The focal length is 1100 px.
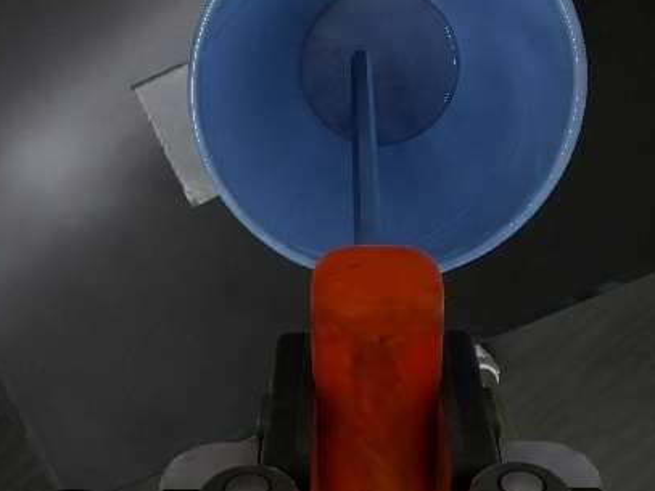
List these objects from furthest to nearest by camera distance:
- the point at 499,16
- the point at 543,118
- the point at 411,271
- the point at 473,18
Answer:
the point at 473,18 > the point at 499,16 > the point at 543,118 > the point at 411,271

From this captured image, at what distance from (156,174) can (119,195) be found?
0.051 ft

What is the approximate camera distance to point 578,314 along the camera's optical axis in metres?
1.389

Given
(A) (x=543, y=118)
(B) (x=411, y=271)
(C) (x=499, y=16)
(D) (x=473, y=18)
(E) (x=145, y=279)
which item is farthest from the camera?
(E) (x=145, y=279)

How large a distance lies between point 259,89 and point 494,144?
0.068m

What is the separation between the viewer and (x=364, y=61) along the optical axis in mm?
295

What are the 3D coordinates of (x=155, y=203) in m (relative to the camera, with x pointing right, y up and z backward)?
(-0.062, 0.015, -0.395)

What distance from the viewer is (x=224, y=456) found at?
0.142m

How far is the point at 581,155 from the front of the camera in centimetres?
38.5

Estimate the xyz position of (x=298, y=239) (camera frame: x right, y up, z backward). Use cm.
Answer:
(-0.7, 0.2, -26.5)

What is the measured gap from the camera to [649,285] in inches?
54.27

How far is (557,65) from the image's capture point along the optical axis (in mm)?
260

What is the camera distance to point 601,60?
14.91 inches

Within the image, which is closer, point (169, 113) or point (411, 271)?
point (411, 271)

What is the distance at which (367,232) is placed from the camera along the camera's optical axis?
0.684ft

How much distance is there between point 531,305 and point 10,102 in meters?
0.199

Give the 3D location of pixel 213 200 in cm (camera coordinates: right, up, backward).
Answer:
(-4.1, 1.6, -39.4)

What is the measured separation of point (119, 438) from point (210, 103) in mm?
192

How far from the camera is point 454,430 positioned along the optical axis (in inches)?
5.57

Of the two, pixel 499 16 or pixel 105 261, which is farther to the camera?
pixel 105 261

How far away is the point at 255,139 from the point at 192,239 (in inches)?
4.31

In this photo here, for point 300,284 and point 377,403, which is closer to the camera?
point 377,403

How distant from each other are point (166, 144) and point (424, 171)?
103 mm
